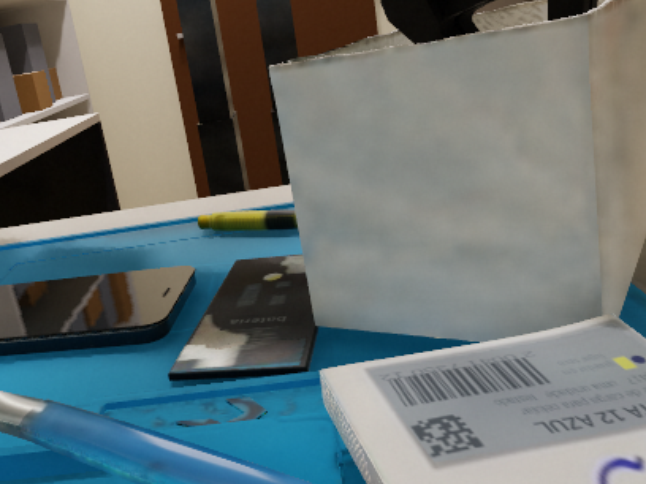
Out of the black phone screen at (92, 299) and the point at (474, 40), which is closer in?
A) the point at (474, 40)
B) the black phone screen at (92, 299)
A

Judging from the image, how far is the black phone screen at (92, 299) from the point at (2, 190)?
A) 243 cm
B) 60 cm
C) 121 cm
D) 489 cm
C

Where along the depth axis is the point at (81, 443), counting from the camera?
A) 2 cm
B) 8 cm
C) 4 cm
D) 16 cm
D

